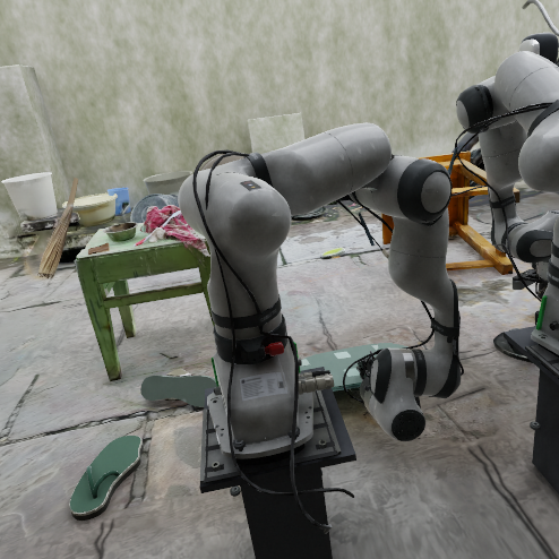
Query: Distance, the green flip-flop at column 105, row 472 to the grey sandal at column 168, row 385 (mm)? Number only.
Result: 301
Query: Distance, the point at column 28, row 309 to the straw broom at column 53, row 257 (mm)? Number only.
Result: 406
Query: Distance, the green stool at column 168, row 259 to the point at column 401, row 470 (mm)? Number only.
Result: 877
Query: Distance, the point at column 36, row 317 to the point at column 192, row 513 (mm)? Number only.
Result: 1453
Query: Distance, the point at column 317, row 158 to the point at column 406, row 446 (mm)? Number only.
Result: 764
Query: Let me know the depth of the green stool at column 168, row 259. Use mm. Number only.
Result: 1453
